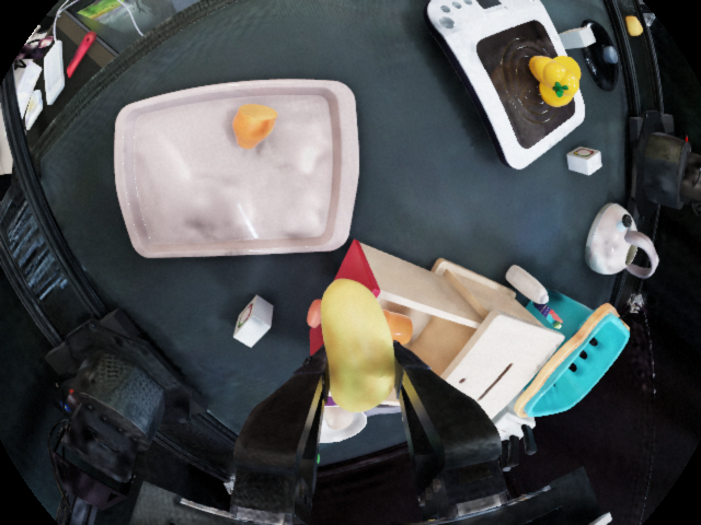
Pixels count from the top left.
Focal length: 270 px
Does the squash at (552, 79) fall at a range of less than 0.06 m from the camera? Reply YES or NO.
NO
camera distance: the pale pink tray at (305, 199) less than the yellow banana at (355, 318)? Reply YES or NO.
NO
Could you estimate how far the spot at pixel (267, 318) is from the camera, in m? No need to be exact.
0.25
